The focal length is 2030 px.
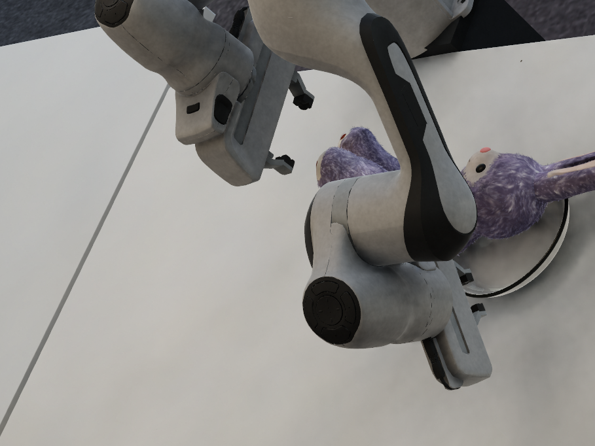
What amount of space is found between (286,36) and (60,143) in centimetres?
138.0

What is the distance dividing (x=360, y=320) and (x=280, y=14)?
32.0 centimetres

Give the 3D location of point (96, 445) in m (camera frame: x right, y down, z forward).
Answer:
(-0.280, 0.310, 2.822)

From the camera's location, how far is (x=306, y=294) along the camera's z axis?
6.803 ft

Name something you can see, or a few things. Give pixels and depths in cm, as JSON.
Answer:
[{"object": "purple bunny doll", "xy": [501, 180], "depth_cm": 234.3}]

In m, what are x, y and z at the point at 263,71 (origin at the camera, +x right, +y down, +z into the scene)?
(-0.039, -0.173, 2.314)

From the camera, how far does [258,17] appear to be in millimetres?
2066

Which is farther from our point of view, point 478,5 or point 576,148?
point 478,5

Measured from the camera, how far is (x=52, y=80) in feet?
11.556

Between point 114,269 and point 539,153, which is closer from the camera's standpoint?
point 539,153

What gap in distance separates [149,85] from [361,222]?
4.158 ft

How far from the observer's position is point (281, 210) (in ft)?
9.277

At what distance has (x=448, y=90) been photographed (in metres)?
2.716

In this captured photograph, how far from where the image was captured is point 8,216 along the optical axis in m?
3.359

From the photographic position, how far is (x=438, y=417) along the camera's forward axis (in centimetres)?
237.4

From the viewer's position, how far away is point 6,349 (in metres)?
3.131

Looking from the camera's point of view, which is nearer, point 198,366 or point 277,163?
point 277,163

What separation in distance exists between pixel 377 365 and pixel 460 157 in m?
0.307
